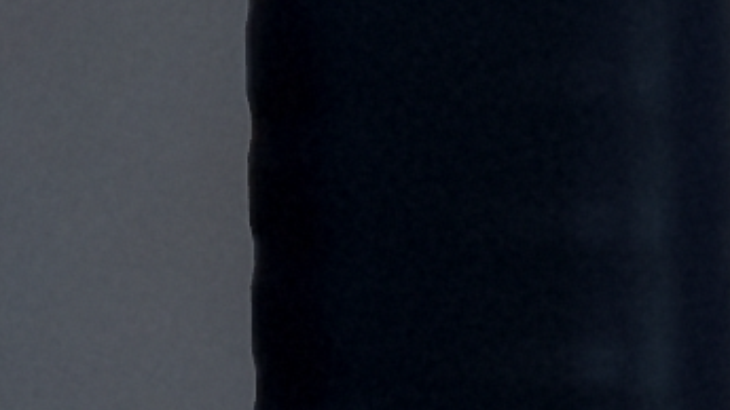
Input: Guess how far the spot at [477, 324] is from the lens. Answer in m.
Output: About 0.086 m from the camera.
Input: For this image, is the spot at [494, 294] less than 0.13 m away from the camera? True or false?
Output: true
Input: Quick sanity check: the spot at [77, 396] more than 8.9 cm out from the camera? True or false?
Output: true
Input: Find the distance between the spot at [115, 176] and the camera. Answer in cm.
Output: Roughly 19.2 cm from the viewpoint.
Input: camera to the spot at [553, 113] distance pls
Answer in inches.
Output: Around 3.4 in.
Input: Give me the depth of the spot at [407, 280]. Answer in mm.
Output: It's about 87 mm away.
